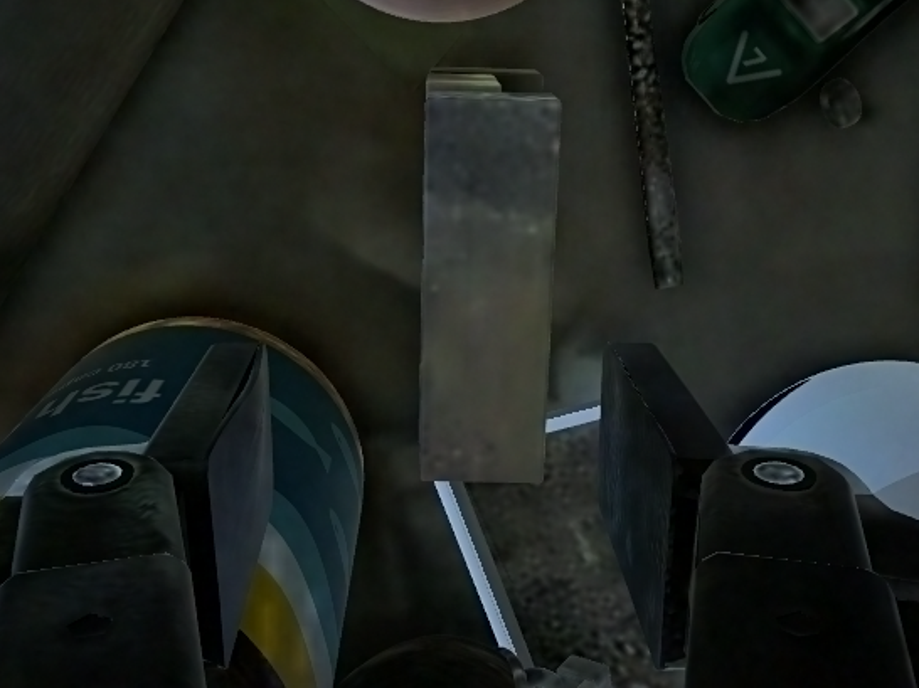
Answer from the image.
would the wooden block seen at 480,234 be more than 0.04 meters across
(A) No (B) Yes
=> A
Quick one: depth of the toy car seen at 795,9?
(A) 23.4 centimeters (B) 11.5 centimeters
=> A
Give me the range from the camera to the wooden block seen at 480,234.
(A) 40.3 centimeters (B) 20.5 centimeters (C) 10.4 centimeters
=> B
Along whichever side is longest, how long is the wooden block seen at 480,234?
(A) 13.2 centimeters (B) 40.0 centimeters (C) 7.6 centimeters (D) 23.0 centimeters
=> C
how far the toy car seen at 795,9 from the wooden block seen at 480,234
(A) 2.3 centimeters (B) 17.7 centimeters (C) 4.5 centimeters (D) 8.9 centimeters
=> D
